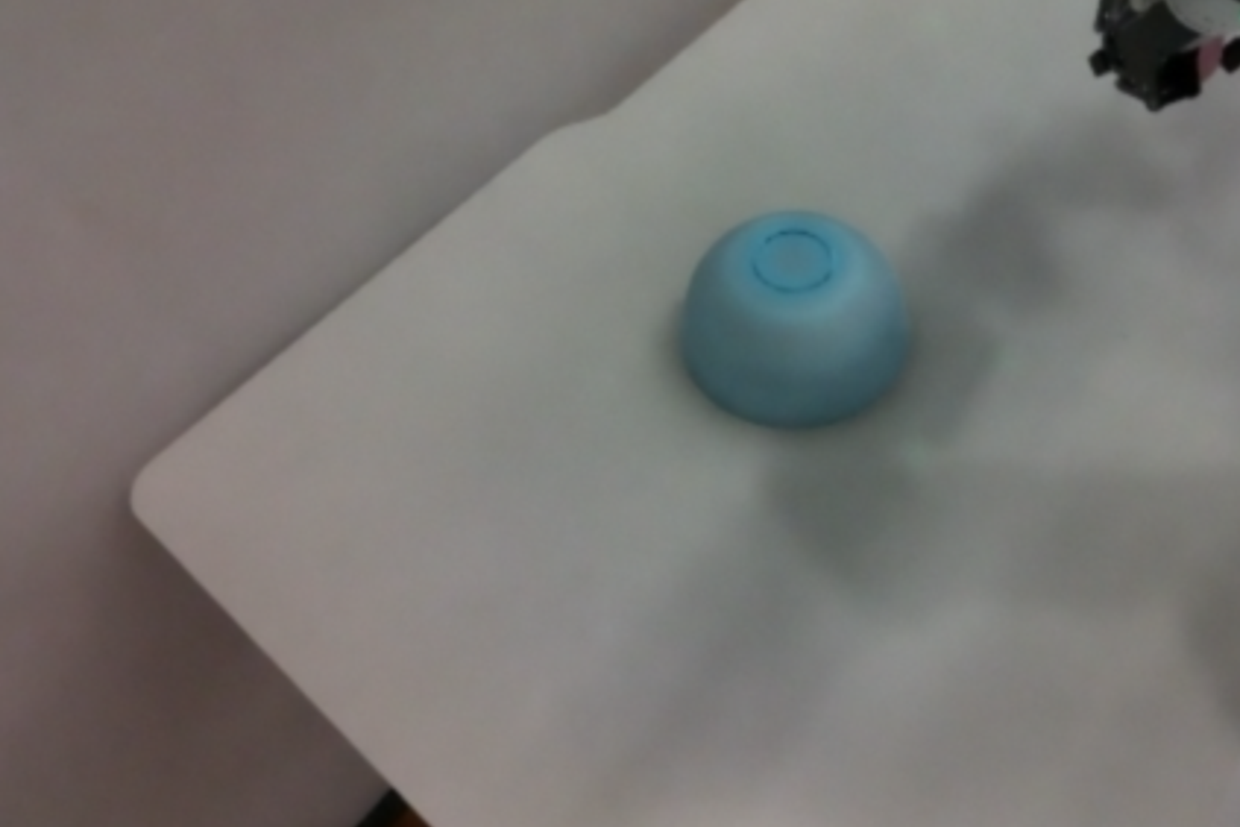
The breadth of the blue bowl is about 0.14 meters.
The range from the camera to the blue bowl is 0.58 meters.
